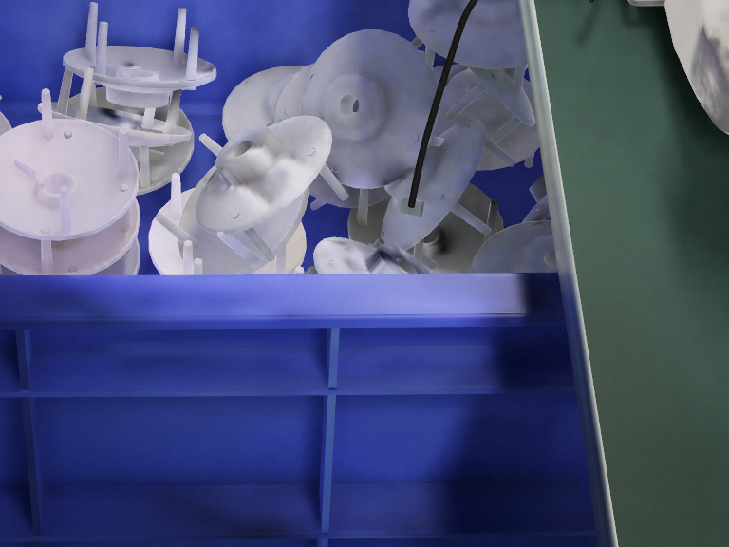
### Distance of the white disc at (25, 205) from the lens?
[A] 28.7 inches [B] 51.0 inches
B

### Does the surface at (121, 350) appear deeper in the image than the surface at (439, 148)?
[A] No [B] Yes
A

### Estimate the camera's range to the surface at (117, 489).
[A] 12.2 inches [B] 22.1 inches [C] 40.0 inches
C

